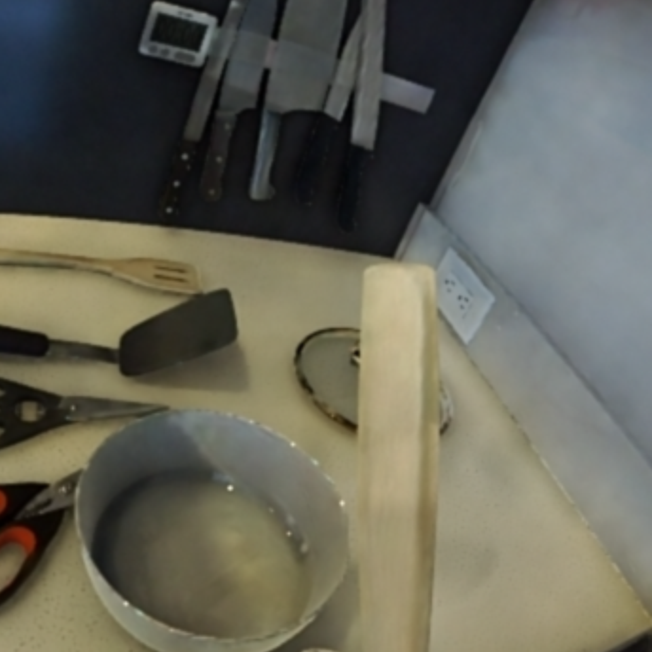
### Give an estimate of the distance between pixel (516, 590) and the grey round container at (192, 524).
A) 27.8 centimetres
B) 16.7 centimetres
A

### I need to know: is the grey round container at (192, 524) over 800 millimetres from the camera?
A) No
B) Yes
A

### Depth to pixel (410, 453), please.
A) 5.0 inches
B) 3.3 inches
A

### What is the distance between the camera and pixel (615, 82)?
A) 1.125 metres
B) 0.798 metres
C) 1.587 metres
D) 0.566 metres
D

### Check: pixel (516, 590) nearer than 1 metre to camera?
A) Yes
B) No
A

